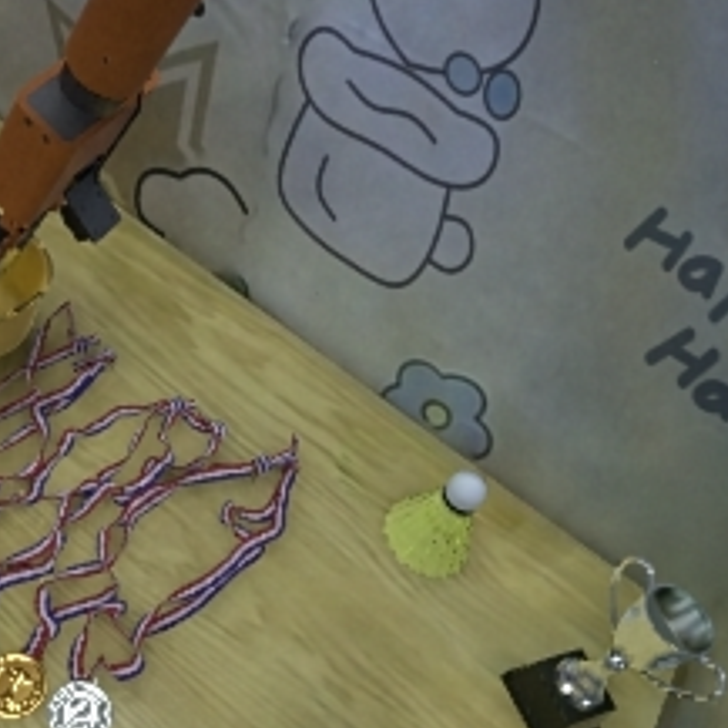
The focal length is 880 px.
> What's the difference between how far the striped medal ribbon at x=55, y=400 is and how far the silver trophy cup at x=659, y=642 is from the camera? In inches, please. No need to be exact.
4 inches
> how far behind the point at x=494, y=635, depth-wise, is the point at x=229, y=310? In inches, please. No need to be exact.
4 inches
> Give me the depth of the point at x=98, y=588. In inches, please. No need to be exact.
21 inches
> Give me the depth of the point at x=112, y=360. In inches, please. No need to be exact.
26 inches
